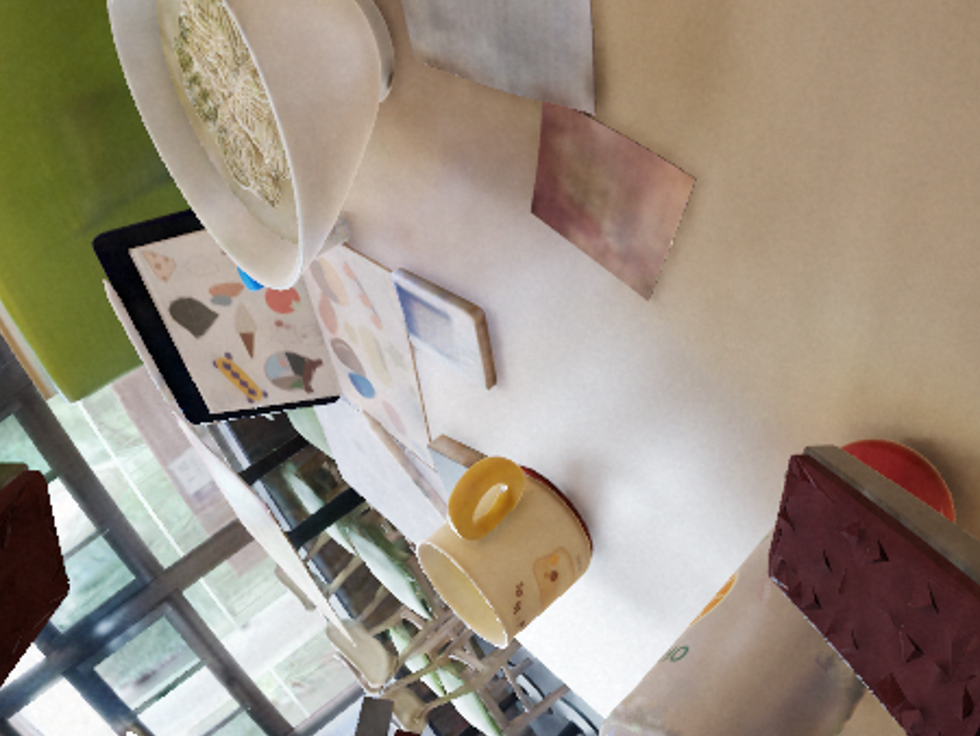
Prompt: What is the remaining forward travel for the fingers to reach the light grey square at (462,16)?
Response: The light grey square at (462,16) is 0.241 m ahead.

Prompt: Exercise: find the lateral displacement from the fingertips to the bottle at (772,717).
Response: Just about 0.095 m to the right.

Prompt: Is the cream mug inside 0.2 m of the manipulator's finger tips? (Y/N)
Response: N

Prompt: to get to the reddish-brown square at (582,177), which way does the gripper go and how far on each axis
Response: 0.074 m to the right, 0.048 m up and 0.225 m forward, gripper frame.

Prompt: Estimate the distance from the fingertips to the white bowl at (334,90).
Response: It's 0.242 m.

